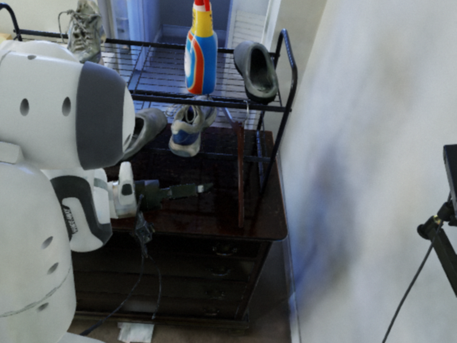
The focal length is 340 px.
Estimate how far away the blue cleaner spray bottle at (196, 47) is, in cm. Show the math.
Physical size: about 7.3 cm
Edges: (185, 47), (216, 48)
Size in the image = sqrt((216 - 185)^2 + (48 - 47)^2) = 31 px
Depth = focal length * physical size / size in the image = 340 * 7.3 / 31 = 80.1 cm
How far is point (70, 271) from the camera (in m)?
0.335
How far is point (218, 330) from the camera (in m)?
1.548
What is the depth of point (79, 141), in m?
0.295
